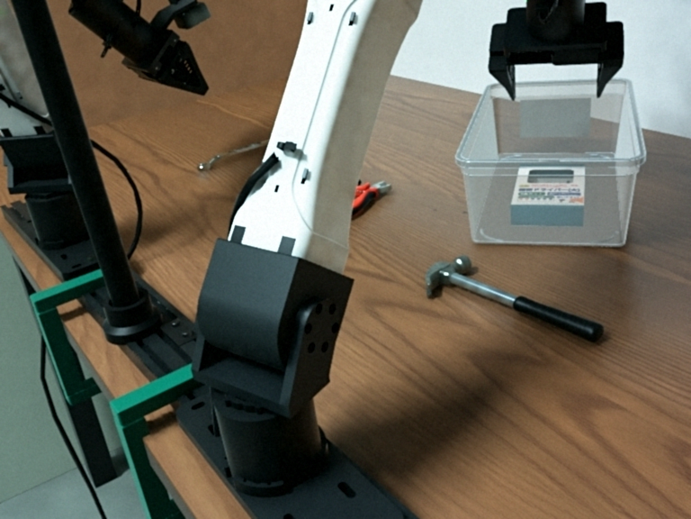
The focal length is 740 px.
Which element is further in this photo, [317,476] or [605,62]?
[605,62]

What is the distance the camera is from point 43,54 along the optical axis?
22.10 inches

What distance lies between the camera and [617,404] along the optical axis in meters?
0.549

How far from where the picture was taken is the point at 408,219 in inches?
34.93

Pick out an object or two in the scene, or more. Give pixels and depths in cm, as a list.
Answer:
- silver wrench [201,168]: 112.5 cm
- clear plastic container [554,130]: 101.1 cm
- hammer [447,272]: 72.4 cm
- pliers [362,192]: 95.8 cm

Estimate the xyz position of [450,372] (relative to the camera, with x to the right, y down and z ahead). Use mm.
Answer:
(86, 93, 607)

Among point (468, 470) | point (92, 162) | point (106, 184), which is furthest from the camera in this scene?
point (106, 184)

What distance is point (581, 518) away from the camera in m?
0.458

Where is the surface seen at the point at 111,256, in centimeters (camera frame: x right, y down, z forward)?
(-20.3, -0.3, 64.1)

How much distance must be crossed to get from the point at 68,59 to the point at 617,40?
1014mm

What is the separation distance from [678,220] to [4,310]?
1.244m

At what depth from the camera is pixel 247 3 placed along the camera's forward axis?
1.536 metres

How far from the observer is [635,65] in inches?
41.67

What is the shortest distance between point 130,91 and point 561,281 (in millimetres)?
1038

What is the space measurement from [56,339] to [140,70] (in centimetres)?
42.3

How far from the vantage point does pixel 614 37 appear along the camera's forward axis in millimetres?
771

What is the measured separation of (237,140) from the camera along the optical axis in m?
1.257

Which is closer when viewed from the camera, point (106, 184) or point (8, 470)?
point (106, 184)
